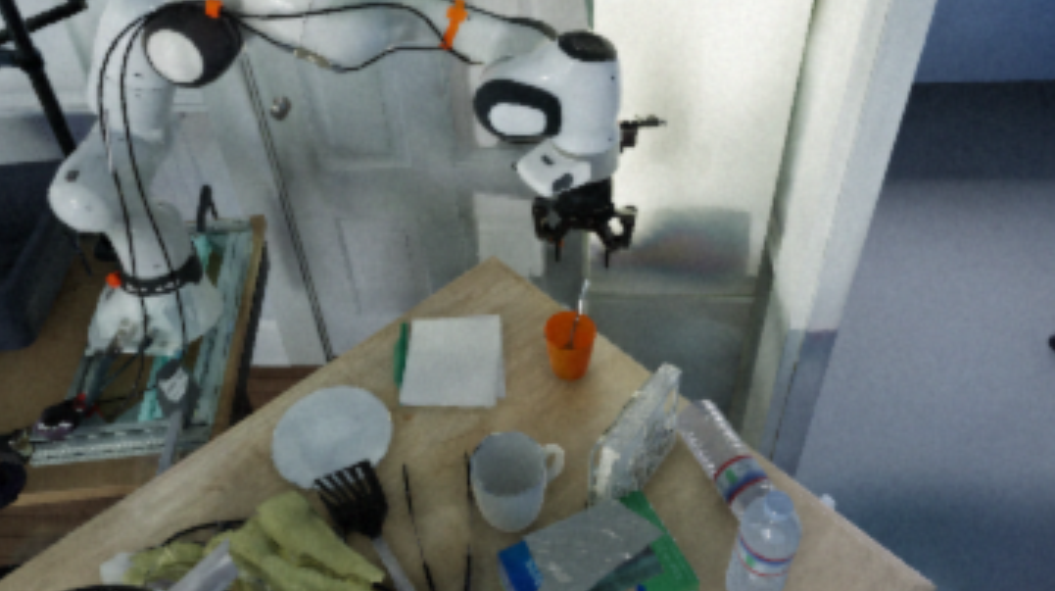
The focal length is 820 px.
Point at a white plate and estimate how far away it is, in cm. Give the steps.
Location: (348, 418)
Edges: (278, 470), (384, 402)
Span in the image = sqrt((384 - 278)^2 + (470 - 402)^2) = 126 px
Actual span: about 17.3 cm
Distance = focal length * actual span / span in the image = 820 * 17.3 / 126 = 112.6 cm
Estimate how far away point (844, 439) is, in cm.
215.6
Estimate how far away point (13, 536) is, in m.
2.107
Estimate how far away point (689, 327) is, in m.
1.523
